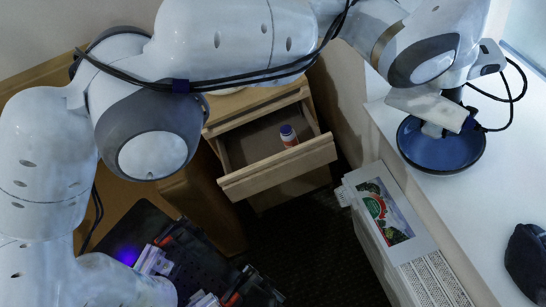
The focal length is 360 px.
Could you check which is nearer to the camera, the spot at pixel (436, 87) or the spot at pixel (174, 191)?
spot at pixel (436, 87)
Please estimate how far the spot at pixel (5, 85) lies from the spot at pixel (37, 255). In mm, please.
1226
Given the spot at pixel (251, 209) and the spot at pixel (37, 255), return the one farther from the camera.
spot at pixel (251, 209)
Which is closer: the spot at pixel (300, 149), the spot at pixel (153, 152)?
spot at pixel (153, 152)
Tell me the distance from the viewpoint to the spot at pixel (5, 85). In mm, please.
1407
